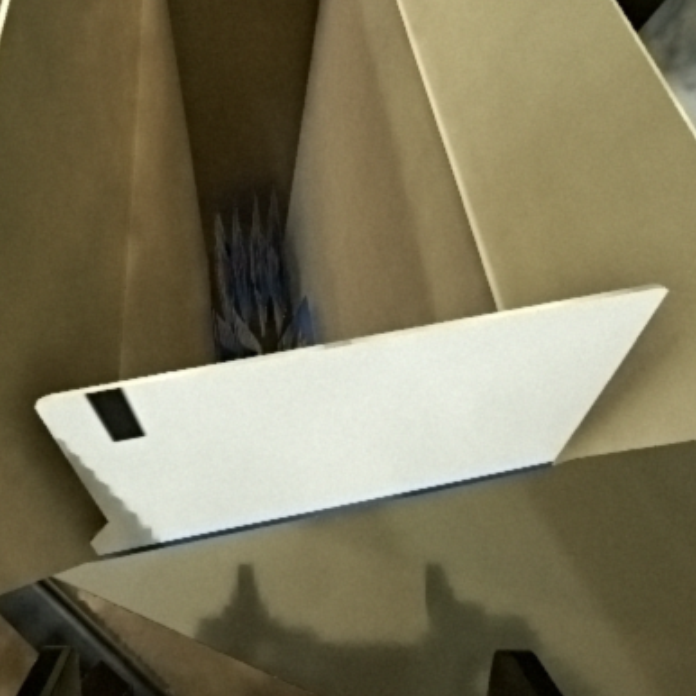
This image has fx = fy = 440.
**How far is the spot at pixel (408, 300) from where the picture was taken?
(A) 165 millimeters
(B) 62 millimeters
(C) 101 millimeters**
C

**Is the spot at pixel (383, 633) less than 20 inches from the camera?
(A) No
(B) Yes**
B

